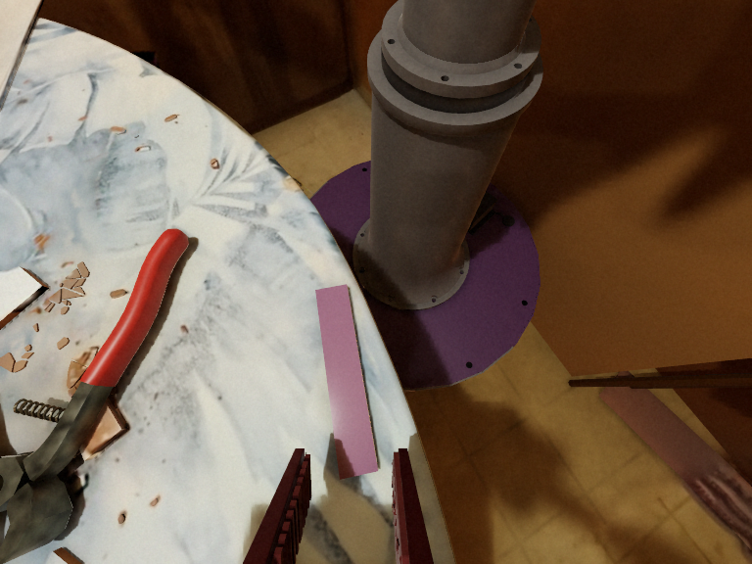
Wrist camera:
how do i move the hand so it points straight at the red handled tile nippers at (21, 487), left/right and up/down 15.5 cm left, 1.6 cm down
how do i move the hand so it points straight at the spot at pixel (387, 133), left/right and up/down 2.2 cm right, 19.8 cm up
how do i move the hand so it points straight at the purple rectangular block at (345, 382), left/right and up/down 0.7 cm left, 2.0 cm up
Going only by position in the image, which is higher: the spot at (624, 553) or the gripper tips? the gripper tips
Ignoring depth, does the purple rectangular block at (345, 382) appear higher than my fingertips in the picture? yes
